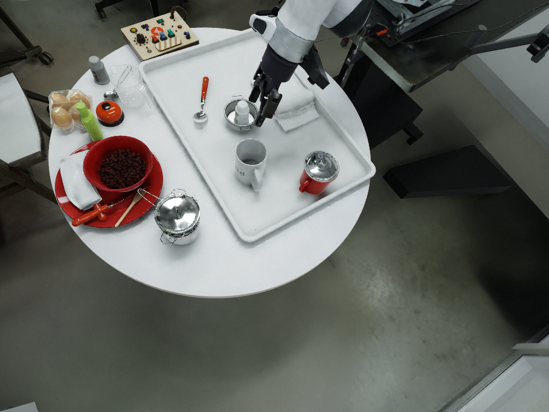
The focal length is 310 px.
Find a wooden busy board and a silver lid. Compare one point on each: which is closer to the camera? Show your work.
Wooden busy board: at (174, 34), depth ≈ 97.4 cm
Silver lid: at (314, 162), depth ≈ 78.8 cm
Compare the depths: 78.8 < 97.4
Closer to the camera: silver lid
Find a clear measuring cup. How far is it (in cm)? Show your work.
Position in the image: (131, 88)
Opposite edges: (117, 94), (142, 80)
Span in the image = √((142 − 117)² + (94 − 80)²) = 29 px
Physical span ≈ 7.7 cm
Distance = focal length × physical span ÷ span in the image = 310 × 7.7 ÷ 29 = 82.3 cm
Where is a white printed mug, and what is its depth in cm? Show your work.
Position in the image: (245, 149)
Opposite edges: (246, 184), (253, 139)
Span in the image = √((253 − 246)² + (184 − 139)²) = 46 px
Physical span ≈ 11.9 cm
Distance = focal length × physical span ÷ span in the image = 310 × 11.9 ÷ 46 = 80.2 cm
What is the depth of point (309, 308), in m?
1.49
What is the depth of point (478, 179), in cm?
177.8
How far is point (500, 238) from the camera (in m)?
1.76
